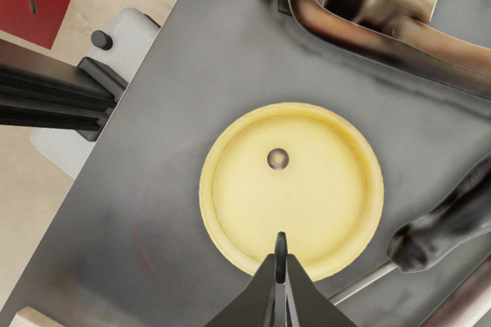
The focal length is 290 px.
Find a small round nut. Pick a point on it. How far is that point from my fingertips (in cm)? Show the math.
Where the fingertips would meet: pixel (280, 265), depth ≈ 11.6 cm
Small round nut: pixel (283, 163), depth ≈ 14.9 cm
Ahead = object depth − fingertip depth = 14.9 − 11.6 = 3.3 cm
Right of the fingertips ≈ 0.1 cm
Down from the fingertips ≈ -4.3 cm
Total distance = √(ahead² + right² + down²) = √(3.3² + 0.1² + (-4.3)²) = 5.4 cm
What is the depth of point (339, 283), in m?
0.167
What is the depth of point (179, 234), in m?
0.164
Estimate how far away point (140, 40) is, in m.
0.728
